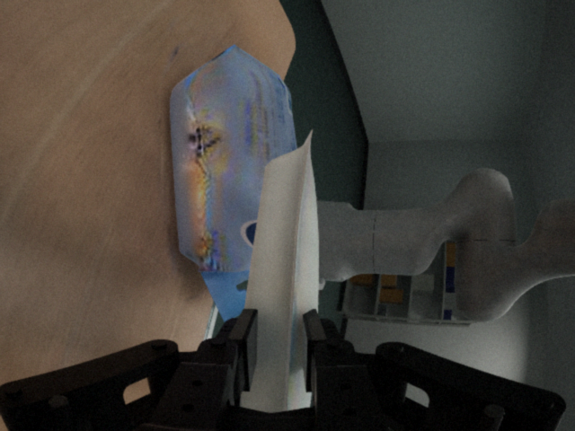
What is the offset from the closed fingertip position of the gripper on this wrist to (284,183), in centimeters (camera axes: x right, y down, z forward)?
(0.2, -6.8, 1.7)

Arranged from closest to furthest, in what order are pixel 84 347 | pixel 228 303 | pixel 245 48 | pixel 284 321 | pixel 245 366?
1. pixel 245 366
2. pixel 284 321
3. pixel 84 347
4. pixel 228 303
5. pixel 245 48

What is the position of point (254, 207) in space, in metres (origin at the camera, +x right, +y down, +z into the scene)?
(-0.027, -0.006, 0.229)

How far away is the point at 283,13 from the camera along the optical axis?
18.25 inches

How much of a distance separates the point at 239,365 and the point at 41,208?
0.177 metres

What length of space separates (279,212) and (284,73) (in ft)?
1.405

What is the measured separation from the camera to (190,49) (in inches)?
10.46

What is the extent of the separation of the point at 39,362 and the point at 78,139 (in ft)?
0.563

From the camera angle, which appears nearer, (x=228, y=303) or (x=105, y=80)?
(x=105, y=80)

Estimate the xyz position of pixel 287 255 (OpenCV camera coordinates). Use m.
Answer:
(0.000, 0.018, 0.122)

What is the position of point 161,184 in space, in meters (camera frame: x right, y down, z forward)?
(-0.120, -0.029, 0.247)

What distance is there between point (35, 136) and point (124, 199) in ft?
0.311

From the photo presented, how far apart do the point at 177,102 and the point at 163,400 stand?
249 mm

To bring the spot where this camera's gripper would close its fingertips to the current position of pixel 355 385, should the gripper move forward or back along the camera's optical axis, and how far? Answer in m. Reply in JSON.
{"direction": "back", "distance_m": 0.067}

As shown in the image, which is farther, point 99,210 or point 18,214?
point 99,210

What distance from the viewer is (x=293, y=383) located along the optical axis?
9.7cm

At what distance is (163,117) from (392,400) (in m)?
0.278

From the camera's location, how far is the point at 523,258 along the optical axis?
281mm

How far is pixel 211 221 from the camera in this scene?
23.0 cm

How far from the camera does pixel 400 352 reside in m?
0.071

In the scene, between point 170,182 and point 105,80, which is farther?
point 170,182

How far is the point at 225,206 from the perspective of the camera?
0.750 ft

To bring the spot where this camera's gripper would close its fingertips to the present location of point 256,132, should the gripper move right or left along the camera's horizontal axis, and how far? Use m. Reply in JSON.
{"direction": "left", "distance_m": 0.022}

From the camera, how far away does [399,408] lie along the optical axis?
0.223 feet

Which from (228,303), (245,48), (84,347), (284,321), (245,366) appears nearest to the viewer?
(245,366)

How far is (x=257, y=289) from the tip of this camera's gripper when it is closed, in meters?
0.023

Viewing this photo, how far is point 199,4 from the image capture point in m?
0.265
